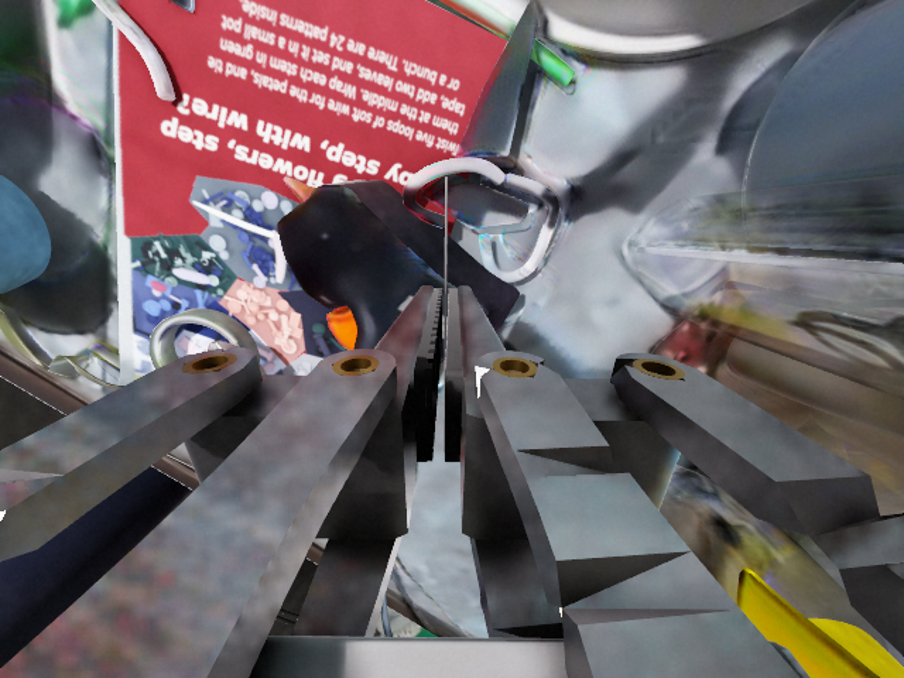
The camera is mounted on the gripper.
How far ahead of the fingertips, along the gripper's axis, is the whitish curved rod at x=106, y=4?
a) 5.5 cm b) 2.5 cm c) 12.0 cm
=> a) 5.5 cm
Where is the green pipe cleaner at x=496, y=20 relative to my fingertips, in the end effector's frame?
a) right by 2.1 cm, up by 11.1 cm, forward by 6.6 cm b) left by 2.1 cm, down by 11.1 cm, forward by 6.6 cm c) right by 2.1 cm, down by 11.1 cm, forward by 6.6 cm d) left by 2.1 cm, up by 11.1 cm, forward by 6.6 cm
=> a) right by 2.1 cm, up by 11.1 cm, forward by 6.6 cm
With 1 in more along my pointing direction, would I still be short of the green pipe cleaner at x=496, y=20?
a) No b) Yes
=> b) Yes
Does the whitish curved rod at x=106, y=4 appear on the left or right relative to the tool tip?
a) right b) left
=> b) left
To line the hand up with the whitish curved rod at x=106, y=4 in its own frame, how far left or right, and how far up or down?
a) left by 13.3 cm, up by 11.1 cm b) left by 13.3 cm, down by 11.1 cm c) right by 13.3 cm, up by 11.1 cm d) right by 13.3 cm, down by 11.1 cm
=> a) left by 13.3 cm, up by 11.1 cm
